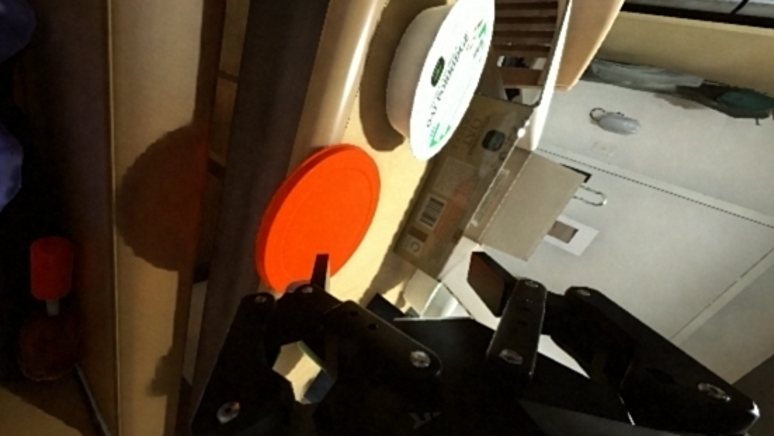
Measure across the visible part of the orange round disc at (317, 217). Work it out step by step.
Real size ≈ 14.5 cm
Edges: (271, 288), (363, 150)
Size in pixels = √((363 − 271)² + (288 − 150)²) = 166 px
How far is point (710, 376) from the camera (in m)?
0.074
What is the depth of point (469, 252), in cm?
66.0
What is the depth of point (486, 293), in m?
0.142
